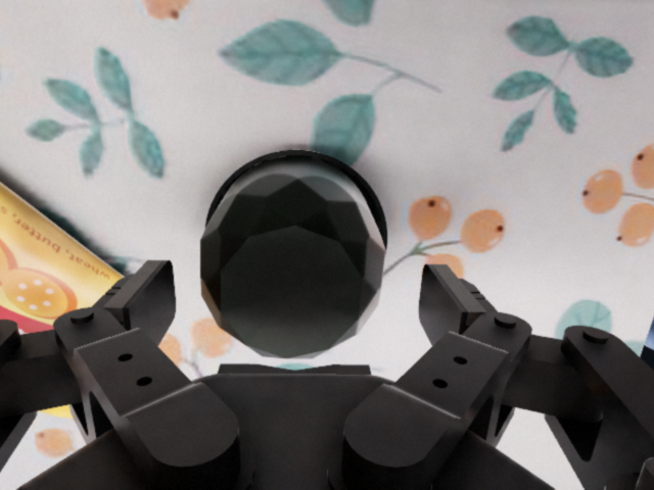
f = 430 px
Q: camera-to-spot at column 472, row 265 minus camera-to-spot at column 488, row 62?
(A) 3.2 centimetres
(B) 5.4 centimetres
A: A
Q: camera-to-spot at column 611, row 291 minus camera-to-black container at column 292, row 299?
(A) 8.2 centimetres
(B) 37.6 centimetres
(C) 80.4 centimetres
(D) 17.6 centimetres
A: A
Q: camera-to-spot at column 145, row 236 minus camera-to-spot at column 157, row 25?
(A) 1.7 centimetres
(B) 3.0 centimetres
A: B
Q: Next, the distance between the black container at column 292, row 299 and the spot at column 157, row 25.
(A) 13.0 centimetres
(B) 28.1 centimetres
A: A
Q: The spot at column 472, row 265 to the spot at column 415, row 38, how far?
(A) 11.2 centimetres
(B) 5.4 centimetres
(C) 1.2 centimetres
(D) 2.6 centimetres
A: A
Q: Checking: how far is the spot at column 488, row 62 from the spot at column 611, row 291?
(A) 34.0 centimetres
(B) 53.8 centimetres
(C) 13.6 centimetres
(D) 21.5 centimetres
A: C
Q: If I'm looking through this camera, how far away is the spot at column 19, row 266?
(A) 9.2 centimetres
(B) 4.6 centimetres
(C) 18.3 centimetres
(D) 2.3 centimetres
A: C
Q: Estimate how far from the lens the spot at column 415, row 38 is.
(A) 37.6 centimetres
(B) 18.5 centimetres
(C) 76.4 centimetres
A: B
